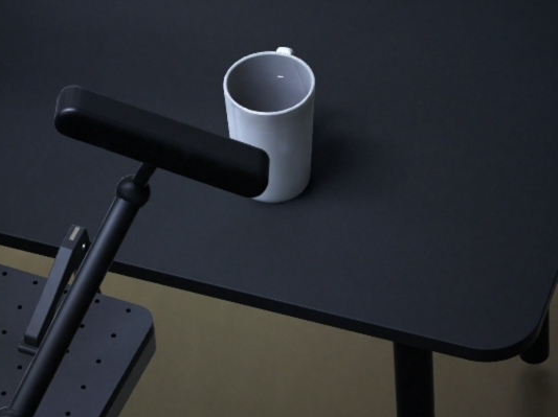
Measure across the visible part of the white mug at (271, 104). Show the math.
Actual size ≈ 14.4 cm
Edge pixels: (265, 51), (284, 200)
Size in the image = √((284 − 265)² + (200 − 51)²) = 150 px
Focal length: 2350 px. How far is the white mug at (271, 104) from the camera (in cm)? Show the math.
Depth = focal length × actual size ÷ size in the image = 2350 × 14.4 ÷ 150 = 225.6 cm
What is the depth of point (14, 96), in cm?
234.9
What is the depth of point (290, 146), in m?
2.179
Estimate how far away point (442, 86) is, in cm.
233.4
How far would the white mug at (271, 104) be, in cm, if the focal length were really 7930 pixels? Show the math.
Depth = focal length × actual size ÷ size in the image = 7930 × 14.4 ÷ 150 = 761.3 cm
